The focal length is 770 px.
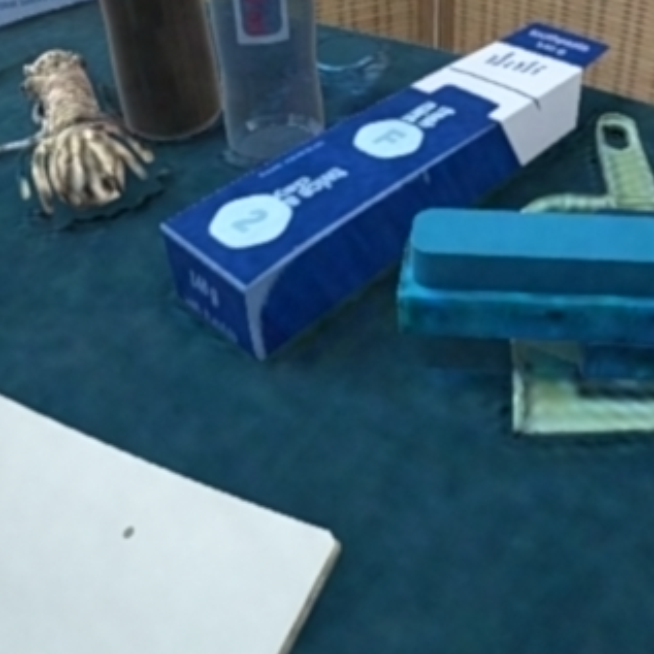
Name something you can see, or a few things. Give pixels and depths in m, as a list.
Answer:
- toothpaste box (329,188): 0.321 m
- bright blue block (601,287): 0.251 m

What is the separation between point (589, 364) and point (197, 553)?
0.153m

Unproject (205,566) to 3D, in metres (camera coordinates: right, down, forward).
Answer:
(-0.039, 0.074, 0.231)

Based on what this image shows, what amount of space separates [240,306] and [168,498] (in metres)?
0.077

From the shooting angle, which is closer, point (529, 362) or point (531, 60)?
point (529, 362)

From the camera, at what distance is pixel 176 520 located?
24.4cm

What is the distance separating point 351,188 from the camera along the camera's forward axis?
0.320m

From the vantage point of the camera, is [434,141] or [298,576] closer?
[298,576]

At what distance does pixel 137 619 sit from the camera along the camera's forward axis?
218mm

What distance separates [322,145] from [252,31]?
2.71 inches

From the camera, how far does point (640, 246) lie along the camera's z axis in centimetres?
24.5

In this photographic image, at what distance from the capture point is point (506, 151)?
37.4 centimetres

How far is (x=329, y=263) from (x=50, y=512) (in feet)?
0.470

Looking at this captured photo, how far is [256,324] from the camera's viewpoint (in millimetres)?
290

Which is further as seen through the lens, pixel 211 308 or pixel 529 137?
pixel 529 137

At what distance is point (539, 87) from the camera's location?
1.251 feet

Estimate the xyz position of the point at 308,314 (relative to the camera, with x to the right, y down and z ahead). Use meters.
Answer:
(-0.008, -0.005, 0.312)

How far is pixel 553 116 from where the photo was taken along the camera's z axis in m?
0.396
